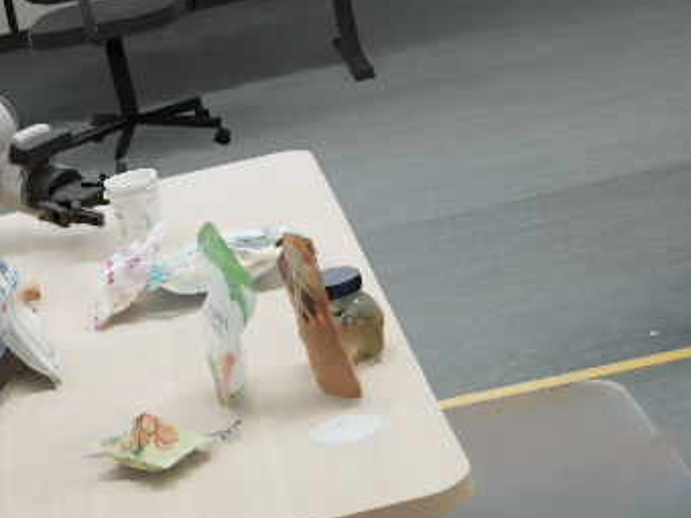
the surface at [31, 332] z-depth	234 cm
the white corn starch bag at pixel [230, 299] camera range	213 cm
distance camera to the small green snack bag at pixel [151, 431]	205 cm
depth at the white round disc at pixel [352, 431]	204 cm
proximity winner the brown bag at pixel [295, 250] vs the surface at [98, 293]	The brown bag at pixel [295, 250]
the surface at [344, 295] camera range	219 cm
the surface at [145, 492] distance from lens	200 cm
